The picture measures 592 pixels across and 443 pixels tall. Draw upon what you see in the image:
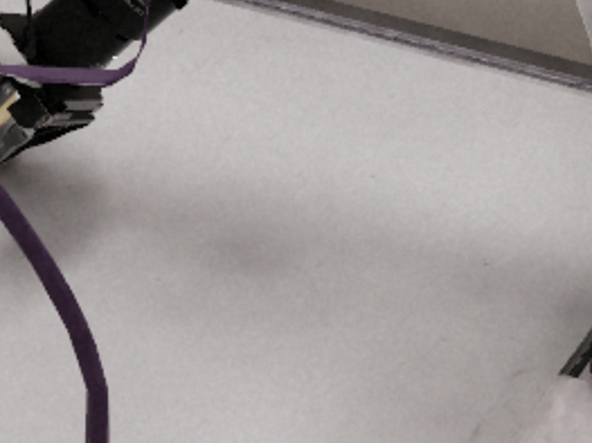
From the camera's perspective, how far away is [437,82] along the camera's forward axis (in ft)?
4.670

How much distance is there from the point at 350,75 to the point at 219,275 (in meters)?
0.279

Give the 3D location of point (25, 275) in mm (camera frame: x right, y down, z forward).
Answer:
(-173, 35, 1205)

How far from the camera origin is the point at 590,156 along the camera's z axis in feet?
4.391

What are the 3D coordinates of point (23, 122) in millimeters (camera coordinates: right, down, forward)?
(-174, -63, 1199)

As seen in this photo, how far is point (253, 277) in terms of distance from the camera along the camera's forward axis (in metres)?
1.208

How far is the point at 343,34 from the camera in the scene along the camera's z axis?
58.44 inches

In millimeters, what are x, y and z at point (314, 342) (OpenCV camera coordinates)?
(11, 74, 1153)

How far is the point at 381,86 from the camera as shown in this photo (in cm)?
141.6

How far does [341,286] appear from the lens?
1.202m

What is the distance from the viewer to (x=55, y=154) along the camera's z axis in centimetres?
132.9

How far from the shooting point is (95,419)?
0.514 metres

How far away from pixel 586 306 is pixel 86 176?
0.356 meters

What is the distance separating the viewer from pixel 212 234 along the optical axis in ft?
4.093
